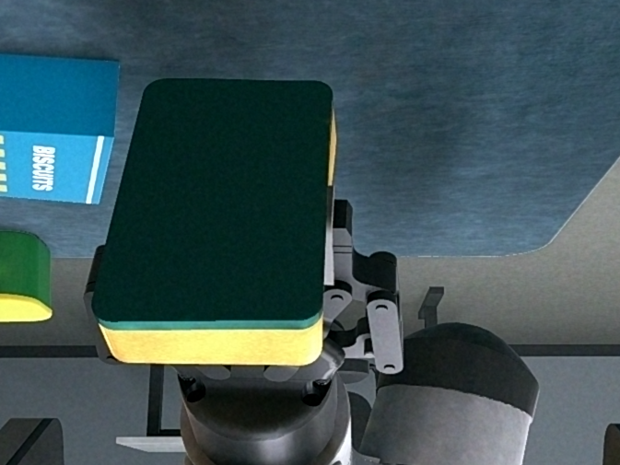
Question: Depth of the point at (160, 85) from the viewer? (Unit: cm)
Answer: 36.1

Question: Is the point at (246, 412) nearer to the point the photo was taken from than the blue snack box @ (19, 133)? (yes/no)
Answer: Yes.

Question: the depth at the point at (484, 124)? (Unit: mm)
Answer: 685

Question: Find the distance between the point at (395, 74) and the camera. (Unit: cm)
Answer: 60.5

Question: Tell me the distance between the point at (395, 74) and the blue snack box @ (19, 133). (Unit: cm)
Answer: 24.3

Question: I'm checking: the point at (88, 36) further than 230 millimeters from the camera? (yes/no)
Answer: Yes.

